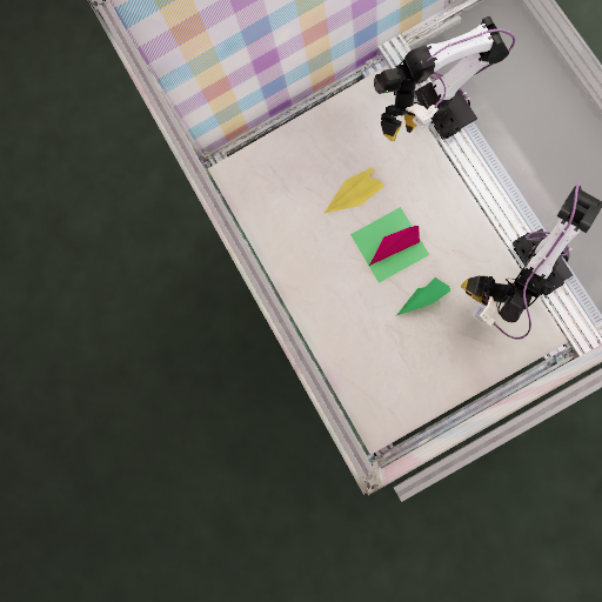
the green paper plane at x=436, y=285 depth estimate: 2.4 m.
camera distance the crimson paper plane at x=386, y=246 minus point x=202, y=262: -0.9 m.
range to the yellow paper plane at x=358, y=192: 2.5 m.
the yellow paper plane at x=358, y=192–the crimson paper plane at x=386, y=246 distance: 0.2 m.
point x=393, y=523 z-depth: 3.0 m.
